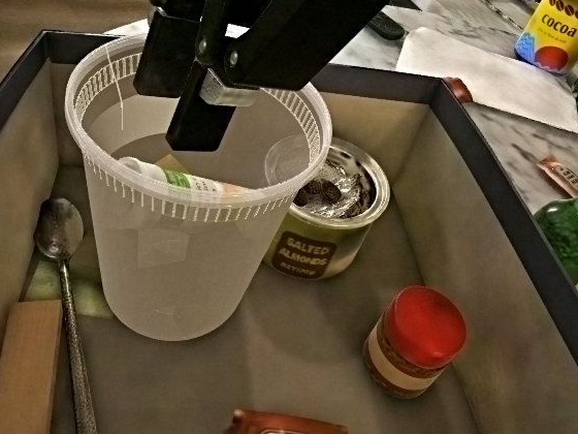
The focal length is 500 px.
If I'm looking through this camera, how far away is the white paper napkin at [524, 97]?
60.6cm
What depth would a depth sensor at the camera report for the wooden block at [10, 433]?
24.1cm
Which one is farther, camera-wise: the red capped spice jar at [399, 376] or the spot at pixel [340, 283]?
the spot at pixel [340, 283]
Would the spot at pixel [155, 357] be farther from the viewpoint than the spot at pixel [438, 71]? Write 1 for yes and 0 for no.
0
